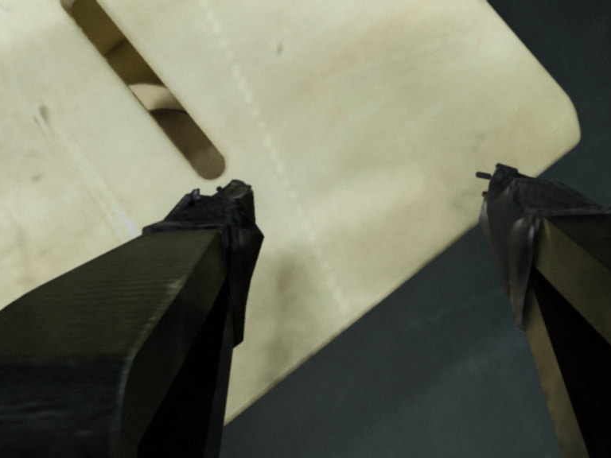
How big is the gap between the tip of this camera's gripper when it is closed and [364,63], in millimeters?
44

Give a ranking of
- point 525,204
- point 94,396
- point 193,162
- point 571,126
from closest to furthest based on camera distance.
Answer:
point 94,396, point 525,204, point 571,126, point 193,162

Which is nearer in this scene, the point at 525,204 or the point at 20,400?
the point at 20,400

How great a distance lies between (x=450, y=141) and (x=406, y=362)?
0.412ft

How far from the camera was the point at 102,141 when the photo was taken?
0.183 metres

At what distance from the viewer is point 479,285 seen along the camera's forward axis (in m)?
0.286

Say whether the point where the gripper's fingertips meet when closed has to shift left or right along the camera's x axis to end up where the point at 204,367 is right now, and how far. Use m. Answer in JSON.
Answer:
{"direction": "left", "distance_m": 0.028}

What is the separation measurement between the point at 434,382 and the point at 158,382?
0.210 meters

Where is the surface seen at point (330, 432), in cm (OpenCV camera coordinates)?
(0.9, 7.3, 28.4)

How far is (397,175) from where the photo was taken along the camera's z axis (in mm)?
179

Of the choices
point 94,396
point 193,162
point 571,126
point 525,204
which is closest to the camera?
point 94,396

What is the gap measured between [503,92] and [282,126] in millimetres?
51

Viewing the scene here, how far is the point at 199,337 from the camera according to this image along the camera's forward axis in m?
0.124

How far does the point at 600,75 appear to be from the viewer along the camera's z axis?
11.43 inches

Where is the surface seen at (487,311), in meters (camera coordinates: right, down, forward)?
(0.066, 0.030, 0.285)

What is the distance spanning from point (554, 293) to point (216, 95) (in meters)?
0.092

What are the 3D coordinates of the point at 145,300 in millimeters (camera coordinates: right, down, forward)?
(-19, 8, 92)

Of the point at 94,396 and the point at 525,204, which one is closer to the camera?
the point at 94,396

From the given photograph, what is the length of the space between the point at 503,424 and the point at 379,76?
6.07 inches

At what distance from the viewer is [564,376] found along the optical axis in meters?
0.116

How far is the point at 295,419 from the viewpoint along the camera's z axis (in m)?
0.285

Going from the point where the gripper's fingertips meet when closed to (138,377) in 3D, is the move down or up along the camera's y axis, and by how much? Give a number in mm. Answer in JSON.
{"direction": "down", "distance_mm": 22}

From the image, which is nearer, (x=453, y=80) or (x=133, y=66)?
(x=453, y=80)

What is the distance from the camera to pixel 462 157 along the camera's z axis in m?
0.179

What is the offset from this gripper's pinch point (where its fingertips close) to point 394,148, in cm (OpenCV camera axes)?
(0.8, -1.1, 2.9)

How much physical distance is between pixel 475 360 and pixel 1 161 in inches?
6.95

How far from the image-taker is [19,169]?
0.183 m
